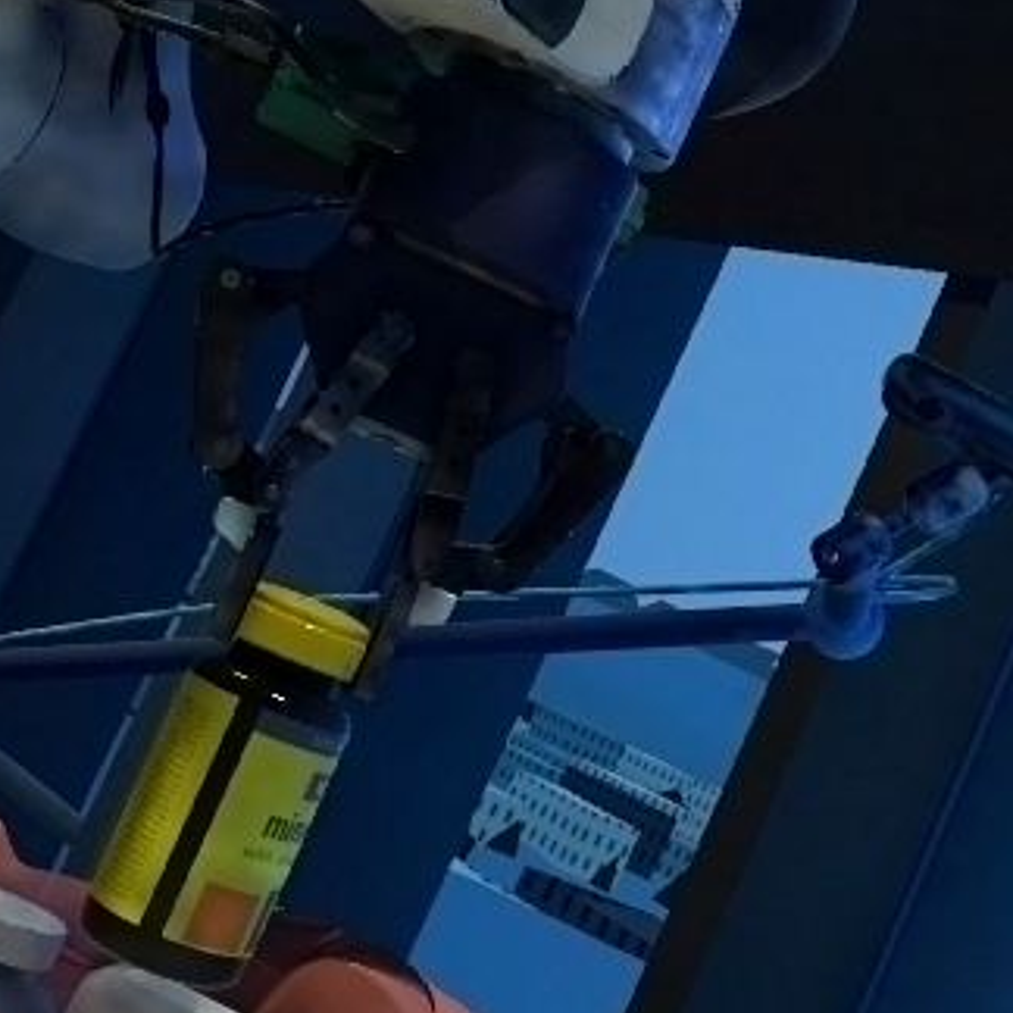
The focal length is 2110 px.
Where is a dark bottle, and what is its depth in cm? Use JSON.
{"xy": [195, 895], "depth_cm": 58.0}
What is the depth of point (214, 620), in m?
0.59
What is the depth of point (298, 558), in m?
2.46
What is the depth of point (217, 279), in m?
0.59
